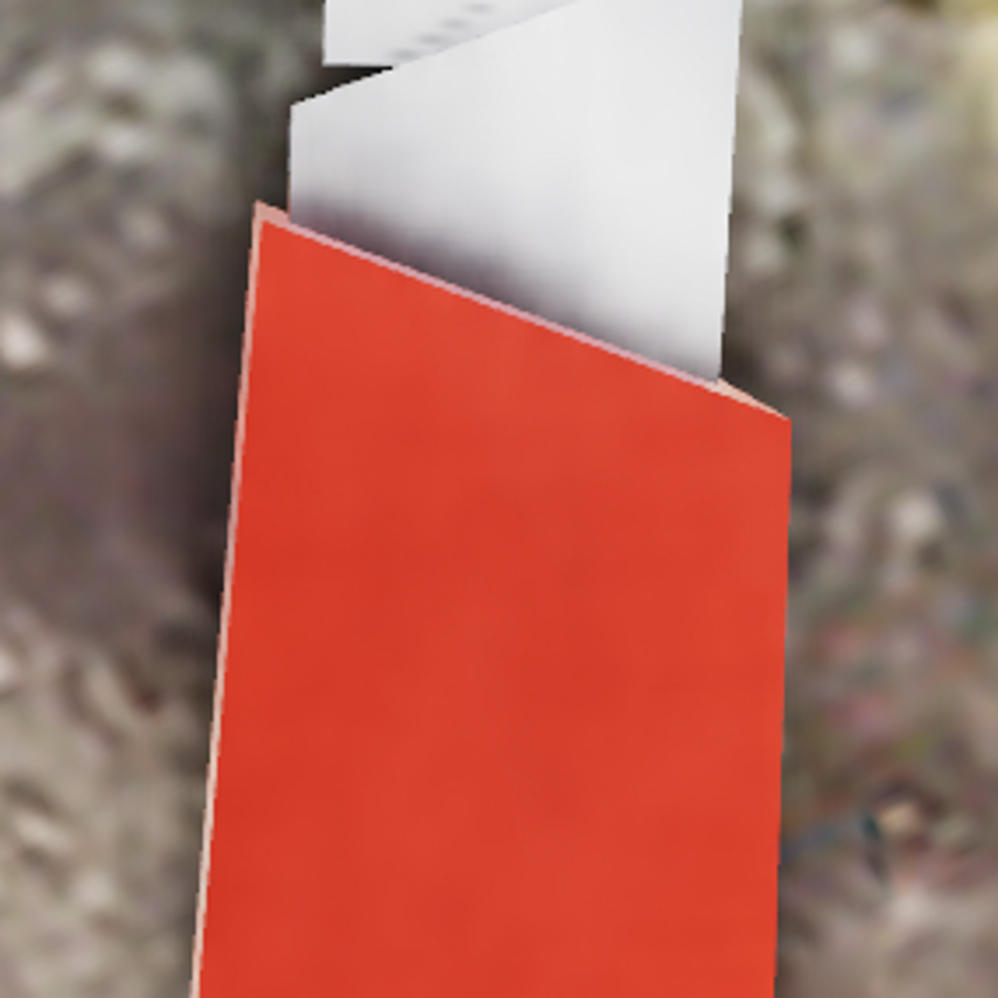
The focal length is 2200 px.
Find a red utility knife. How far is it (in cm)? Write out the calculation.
Location: (477, 488)
Edge pixels: (235, 469), (787, 486)
Apparent size = √((787 − 235)² + (486 − 469)²) = 552 px
Physical size ≈ 2.5 cm
Distance from the camera = focal length × physical size / apparent size = 2200 × 2.5 / 552 = 10.0 cm
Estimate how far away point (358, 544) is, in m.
0.101
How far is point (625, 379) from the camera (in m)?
0.100
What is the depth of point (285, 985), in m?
0.105
